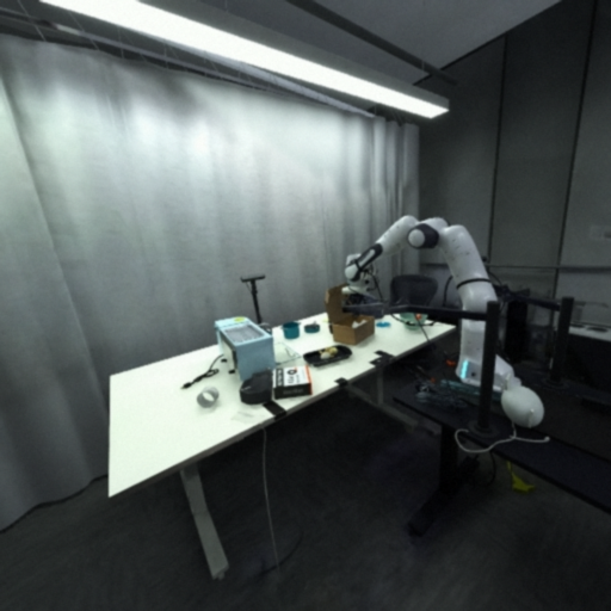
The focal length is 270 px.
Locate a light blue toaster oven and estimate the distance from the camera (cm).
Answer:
(240, 335), 132.1 cm

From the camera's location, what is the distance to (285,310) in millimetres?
2351

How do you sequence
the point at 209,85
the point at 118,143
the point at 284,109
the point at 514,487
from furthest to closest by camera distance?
the point at 284,109, the point at 209,85, the point at 118,143, the point at 514,487

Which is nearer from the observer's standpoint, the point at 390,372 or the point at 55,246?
the point at 55,246

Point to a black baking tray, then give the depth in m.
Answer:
[315,355], 1.483 m

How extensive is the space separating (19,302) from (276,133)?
6.270 feet

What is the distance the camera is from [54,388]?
1.54 m

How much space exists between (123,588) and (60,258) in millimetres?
1628

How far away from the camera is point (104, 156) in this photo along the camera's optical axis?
1.51 meters

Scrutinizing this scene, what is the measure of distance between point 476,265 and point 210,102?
1.88 m

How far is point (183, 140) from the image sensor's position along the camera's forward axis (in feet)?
5.65

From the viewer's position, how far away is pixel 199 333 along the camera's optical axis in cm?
195.0

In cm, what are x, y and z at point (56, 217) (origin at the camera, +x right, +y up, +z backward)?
(-133.0, 46.9, -145.3)

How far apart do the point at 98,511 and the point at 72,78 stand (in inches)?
92.06

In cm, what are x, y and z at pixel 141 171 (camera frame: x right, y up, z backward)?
(-97.9, 80.1, -162.2)

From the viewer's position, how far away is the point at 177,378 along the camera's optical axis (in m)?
1.38

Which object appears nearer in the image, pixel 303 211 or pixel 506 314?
pixel 303 211

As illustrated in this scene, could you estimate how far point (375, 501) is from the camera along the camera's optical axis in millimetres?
1460

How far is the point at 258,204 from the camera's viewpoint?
2.06 meters
